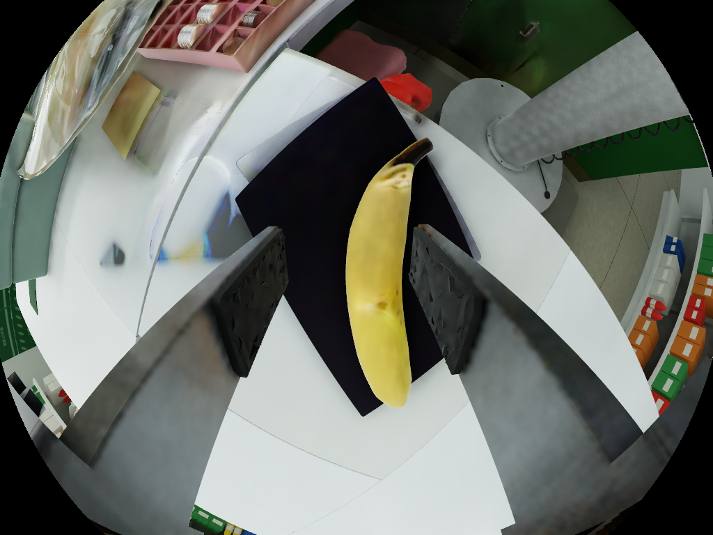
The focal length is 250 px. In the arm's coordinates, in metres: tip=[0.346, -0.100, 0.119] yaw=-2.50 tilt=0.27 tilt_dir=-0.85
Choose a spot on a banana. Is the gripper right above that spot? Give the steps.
Banana: at (382, 315)
Going straight down, the gripper lands at: (350, 247)
Error right in the image ≈ 0.016 m
Error up in the image ≈ -0.035 m
Image right, in the arm's axes = (cos(yaw), sin(yaw)) = (cos(-2.50), sin(-2.50)) = (-0.801, -0.598)
Image up, in the arm's axes = (-sin(yaw), cos(yaw)) = (0.598, -0.801)
Move = error right · image right + error up · image up = 0.016 · (-0.801, -0.598) + (-0.035) · (0.598, -0.801) = (-0.034, 0.018) m
New position = tip + move = (0.346, -0.100) + (-0.034, 0.018) = (0.312, -0.082) m
Distance to move = √((-0.034)² + 0.018²) = 0.038 m
Lined up (within 0.02 m)? 0.038 ≥ 0.02, so no
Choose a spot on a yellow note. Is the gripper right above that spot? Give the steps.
Yellow note: at (136, 93)
Going straight down, the gripper lands at: (350, 247)
Error right in the image ≈ -0.221 m
Error up in the image ≈ 0.167 m
Image right, in the arm's axes = (cos(yaw), sin(yaw)) = (cos(-2.50), sin(-2.50)) = (-0.801, -0.598)
Image up, in the arm's axes = (-sin(yaw), cos(yaw)) = (0.598, -0.801)
Move = error right · image right + error up · image up = -0.221 · (-0.801, -0.598) + 0.167 · (0.598, -0.801) = (0.277, -0.002) m
New position = tip + move = (0.346, -0.100) + (0.277, -0.002) = (0.623, -0.102) m
Distance to move = √(0.277² + (-0.002)²) = 0.277 m
Lined up (within 0.02 m)? 0.277 ≥ 0.02, so no
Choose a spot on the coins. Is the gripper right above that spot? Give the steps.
Coins: at (197, 29)
Going straight down, the gripper lands at: (350, 247)
Error right in the image ≈ -0.124 m
Error up in the image ≈ 0.185 m
Image right, in the arm's axes = (cos(yaw), sin(yaw)) = (cos(-2.50), sin(-2.50)) = (-0.801, -0.598)
Image up, in the arm's axes = (-sin(yaw), cos(yaw)) = (0.598, -0.801)
Move = error right · image right + error up · image up = -0.124 · (-0.801, -0.598) + 0.185 · (0.598, -0.801) = (0.210, -0.074) m
New position = tip + move = (0.346, -0.100) + (0.210, -0.074) = (0.556, -0.174) m
Distance to move = √(0.210² + (-0.074)²) = 0.223 m
Lined up (within 0.02 m)? 0.223 ≥ 0.02, so no
